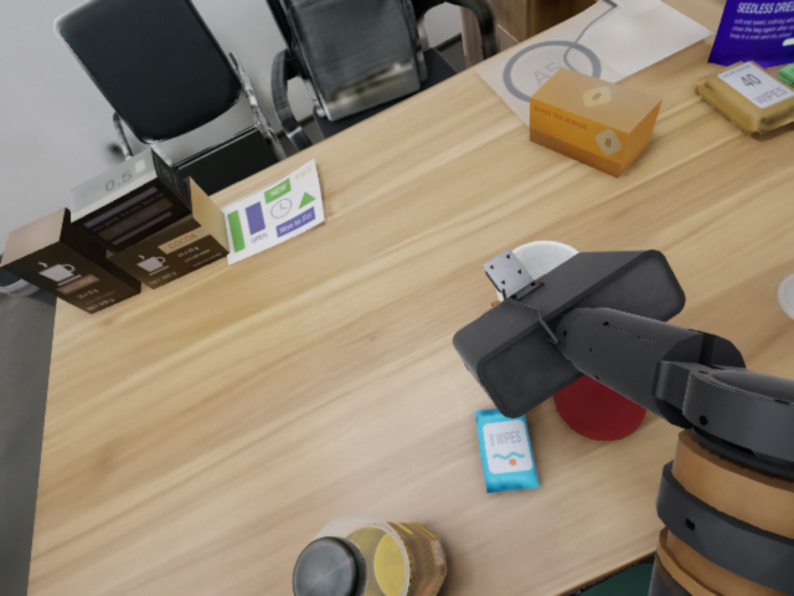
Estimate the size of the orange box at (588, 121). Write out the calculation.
Physical size: about 17.1 cm
Opposite edges: (529, 103), (649, 141)
Size in the image = sqrt((649 - 529)^2 + (141 - 103)^2) = 126 px
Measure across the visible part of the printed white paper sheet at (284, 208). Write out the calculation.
Physical size: about 18.1 cm
Opposite edges: (228, 240), (319, 189)
Size in the image = sqrt((319 - 228)^2 + (240 - 189)^2) = 104 px
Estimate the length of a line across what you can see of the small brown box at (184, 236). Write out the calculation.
Physical size: about 17.5 cm
Opposite edges: (139, 279), (217, 206)
Size in the image = sqrt((217 - 139)^2 + (279 - 206)^2) = 107 px
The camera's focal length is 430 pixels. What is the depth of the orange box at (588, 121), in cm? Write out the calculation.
Depth = focal length * physical size / size in the image = 430 * 17.1 / 126 = 58.4 cm
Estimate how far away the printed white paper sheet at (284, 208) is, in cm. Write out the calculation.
Depth = focal length * physical size / size in the image = 430 * 18.1 / 104 = 74.8 cm
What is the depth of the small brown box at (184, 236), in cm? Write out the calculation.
Depth = focal length * physical size / size in the image = 430 * 17.5 / 107 = 70.3 cm
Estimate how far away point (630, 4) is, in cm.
75.3
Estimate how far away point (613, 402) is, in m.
0.456
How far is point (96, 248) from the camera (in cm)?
66.8
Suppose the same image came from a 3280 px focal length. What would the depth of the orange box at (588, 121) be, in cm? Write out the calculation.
Depth = focal length * physical size / size in the image = 3280 * 17.1 / 126 = 445.1 cm
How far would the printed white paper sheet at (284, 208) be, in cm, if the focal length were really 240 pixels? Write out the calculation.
Depth = focal length * physical size / size in the image = 240 * 18.1 / 104 = 41.8 cm
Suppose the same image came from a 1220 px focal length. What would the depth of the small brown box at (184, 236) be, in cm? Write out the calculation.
Depth = focal length * physical size / size in the image = 1220 * 17.5 / 107 = 199.5 cm
